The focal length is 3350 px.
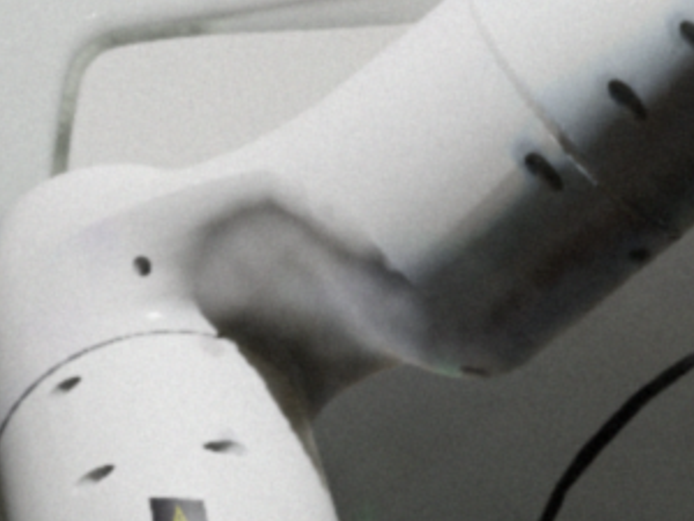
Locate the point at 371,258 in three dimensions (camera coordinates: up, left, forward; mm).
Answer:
(1, -8, 1067)

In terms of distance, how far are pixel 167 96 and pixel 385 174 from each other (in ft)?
2.718

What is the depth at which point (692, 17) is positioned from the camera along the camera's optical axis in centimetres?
103.3

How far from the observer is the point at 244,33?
6.221ft

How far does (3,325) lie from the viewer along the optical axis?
3.795ft

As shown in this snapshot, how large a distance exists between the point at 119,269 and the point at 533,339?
146mm

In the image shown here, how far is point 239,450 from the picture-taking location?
1.082 metres

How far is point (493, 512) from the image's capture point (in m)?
2.006

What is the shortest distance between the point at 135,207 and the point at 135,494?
119 millimetres

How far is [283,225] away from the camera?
109.2 cm

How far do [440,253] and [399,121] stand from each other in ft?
0.146

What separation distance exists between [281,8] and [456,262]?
0.870 meters

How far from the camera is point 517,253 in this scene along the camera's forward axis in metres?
1.060

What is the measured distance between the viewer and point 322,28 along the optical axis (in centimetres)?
191.9

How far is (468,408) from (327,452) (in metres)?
0.086

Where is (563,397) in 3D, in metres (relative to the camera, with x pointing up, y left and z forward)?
(-0.080, -0.126, 1.956)

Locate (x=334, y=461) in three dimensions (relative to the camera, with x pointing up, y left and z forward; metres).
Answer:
(-0.118, 0.007, 1.962)

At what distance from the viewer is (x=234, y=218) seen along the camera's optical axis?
1.109 m
